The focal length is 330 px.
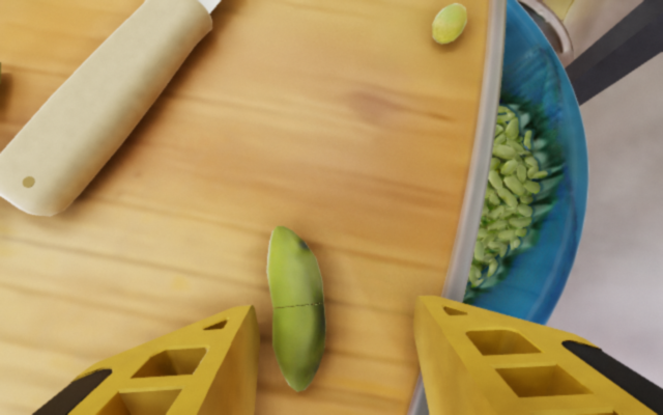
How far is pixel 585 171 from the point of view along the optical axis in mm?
244

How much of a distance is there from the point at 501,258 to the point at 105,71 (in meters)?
0.291

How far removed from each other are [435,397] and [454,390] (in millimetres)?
16

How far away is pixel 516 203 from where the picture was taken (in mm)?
270

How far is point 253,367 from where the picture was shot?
0.083m

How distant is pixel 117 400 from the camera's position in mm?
53

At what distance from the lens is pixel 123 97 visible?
95 millimetres

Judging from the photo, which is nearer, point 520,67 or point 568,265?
point 568,265

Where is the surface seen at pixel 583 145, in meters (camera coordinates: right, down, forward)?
(0.192, -0.047, 0.249)

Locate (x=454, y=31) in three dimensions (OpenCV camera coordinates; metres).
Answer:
(0.041, -0.059, 0.110)

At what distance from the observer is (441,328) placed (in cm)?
6.8

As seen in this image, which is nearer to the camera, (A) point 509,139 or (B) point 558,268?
(B) point 558,268

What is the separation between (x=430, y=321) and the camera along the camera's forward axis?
0.076 meters

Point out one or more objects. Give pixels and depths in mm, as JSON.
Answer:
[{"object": "blue bowl", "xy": [541, 80], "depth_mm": 268}, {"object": "beige handled knife", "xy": [164, 28], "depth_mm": 99}, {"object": "loose bean", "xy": [447, 32], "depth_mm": 110}]

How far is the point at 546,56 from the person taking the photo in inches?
10.39

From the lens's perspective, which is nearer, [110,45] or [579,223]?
[110,45]

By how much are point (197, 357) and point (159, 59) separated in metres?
0.085

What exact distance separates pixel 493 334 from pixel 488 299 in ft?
0.717
